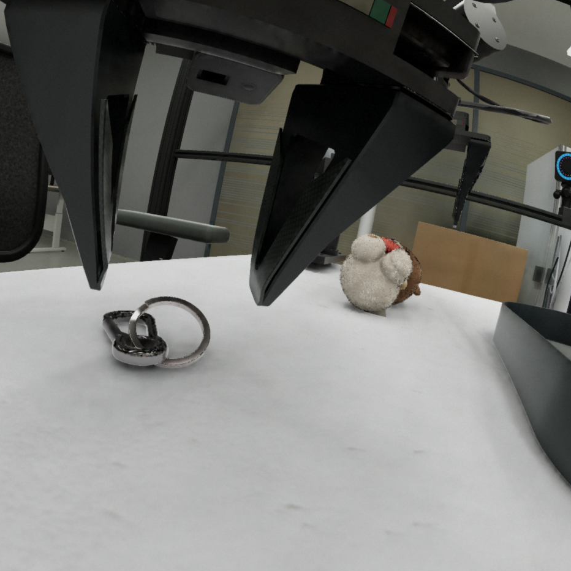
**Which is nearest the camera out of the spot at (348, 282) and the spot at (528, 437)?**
The spot at (528, 437).

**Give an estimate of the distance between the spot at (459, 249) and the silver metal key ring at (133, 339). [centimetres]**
198.9 centimeters.

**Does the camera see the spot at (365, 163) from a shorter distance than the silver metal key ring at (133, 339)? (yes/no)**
Yes.

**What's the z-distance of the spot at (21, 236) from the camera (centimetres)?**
60.2 centimeters.

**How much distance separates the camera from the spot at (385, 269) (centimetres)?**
22.7 centimeters.

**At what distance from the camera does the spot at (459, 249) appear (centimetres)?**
175.4 centimeters.

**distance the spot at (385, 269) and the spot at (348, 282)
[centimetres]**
2.9 centimeters.

